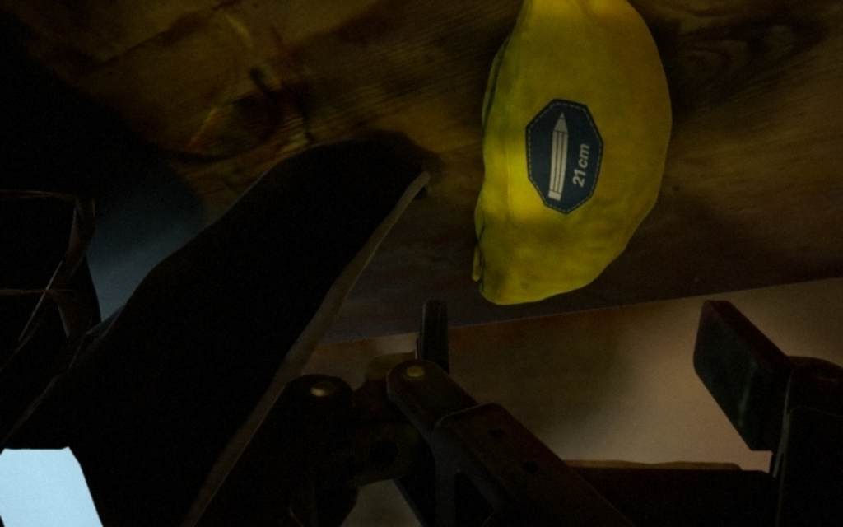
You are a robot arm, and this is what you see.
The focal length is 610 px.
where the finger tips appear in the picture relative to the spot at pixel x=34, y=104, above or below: Below.
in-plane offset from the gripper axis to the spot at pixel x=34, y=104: 10.1 inches to the left / 1.7 inches up.
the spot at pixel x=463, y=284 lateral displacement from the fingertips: 1.0 inches to the left.
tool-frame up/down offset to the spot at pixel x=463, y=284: 3.4 inches down.
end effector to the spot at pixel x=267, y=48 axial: 4.9 inches.
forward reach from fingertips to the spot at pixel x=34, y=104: 6.3 inches.
